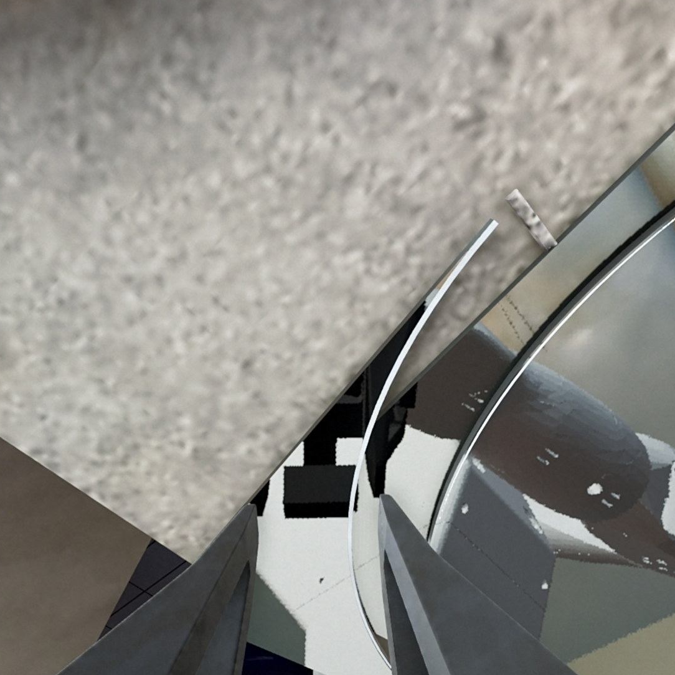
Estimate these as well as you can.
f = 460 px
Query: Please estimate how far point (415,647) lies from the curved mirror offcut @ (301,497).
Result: About 48 millimetres
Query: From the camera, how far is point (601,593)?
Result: About 153 millimetres
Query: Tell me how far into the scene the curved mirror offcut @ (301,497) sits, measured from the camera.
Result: About 133 millimetres
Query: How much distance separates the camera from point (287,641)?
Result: About 160 millimetres
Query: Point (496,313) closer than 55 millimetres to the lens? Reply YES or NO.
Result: NO
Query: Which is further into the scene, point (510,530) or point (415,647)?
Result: Point (510,530)
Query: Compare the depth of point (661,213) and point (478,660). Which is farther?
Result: Point (661,213)
